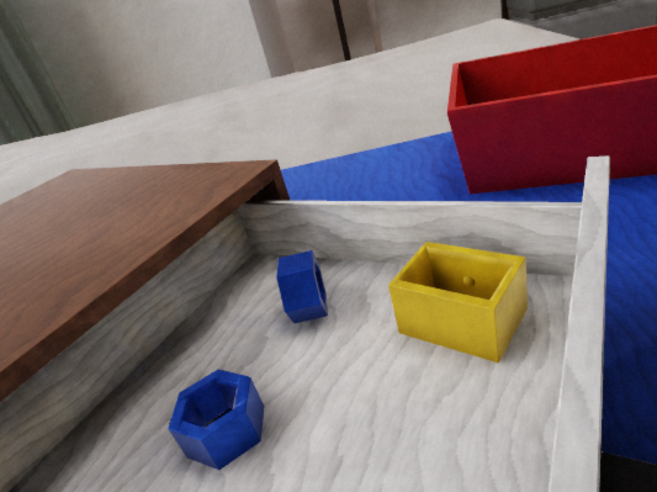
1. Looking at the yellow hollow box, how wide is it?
1.5 in
